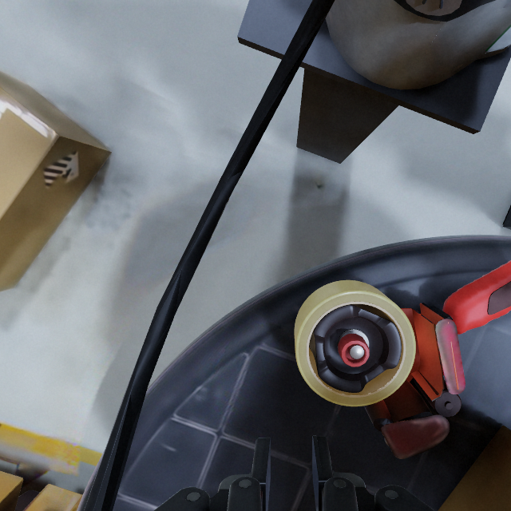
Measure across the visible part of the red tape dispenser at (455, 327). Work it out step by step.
True size: about 17.4 cm
Edge pixels: (381, 431), (500, 266)
Size in the image = sqrt((500 - 381)^2 + (431 - 266)^2) = 203 px
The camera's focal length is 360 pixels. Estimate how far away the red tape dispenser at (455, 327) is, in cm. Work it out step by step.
Distance from the camera = focal length * true size / size in the image = 360 * 17.4 / 203 = 30.9 cm
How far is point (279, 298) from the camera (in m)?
0.363
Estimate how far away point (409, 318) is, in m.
0.351
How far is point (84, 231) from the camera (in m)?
1.038
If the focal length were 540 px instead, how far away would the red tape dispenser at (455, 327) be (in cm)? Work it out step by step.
Distance from the camera = focal length * true size / size in the image = 540 * 17.4 / 203 = 46.3 cm
